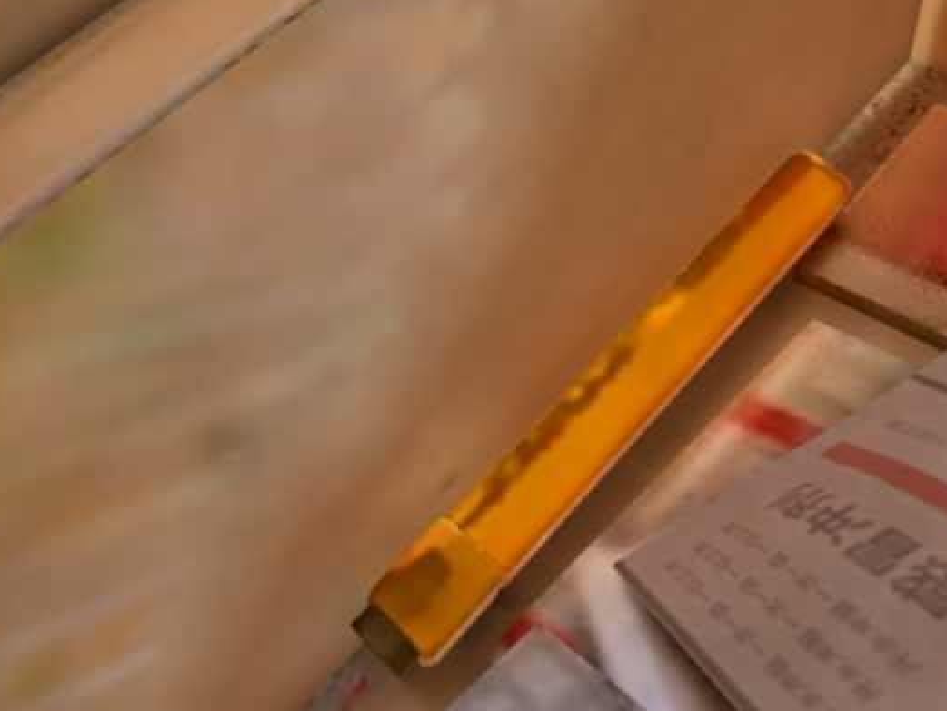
<question>depth of the flat red packet
Round it.</question>
<answer>About 19cm from the camera.</answer>
<question>Determine whether the yellow utility knife is narrower than 3cm. Reply YES or NO.</question>
<answer>YES</answer>
<question>The flat red packet at (931, 253) and the yellow utility knife at (698, 313): distance? Round it.</question>
<answer>Around 6cm, point to point.</answer>
